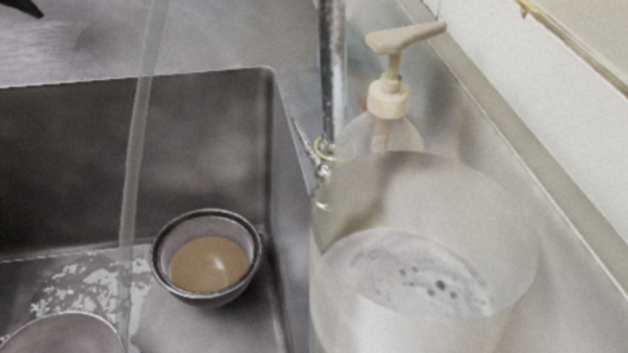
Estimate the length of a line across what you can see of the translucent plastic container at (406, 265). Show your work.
Real size ≈ 13.8 cm
Edge pixels: (309, 290), (527, 290)
Size in the image = 527 − 309 = 218 px
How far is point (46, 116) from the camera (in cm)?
76.5
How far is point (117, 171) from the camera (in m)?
0.842
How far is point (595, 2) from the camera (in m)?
0.384
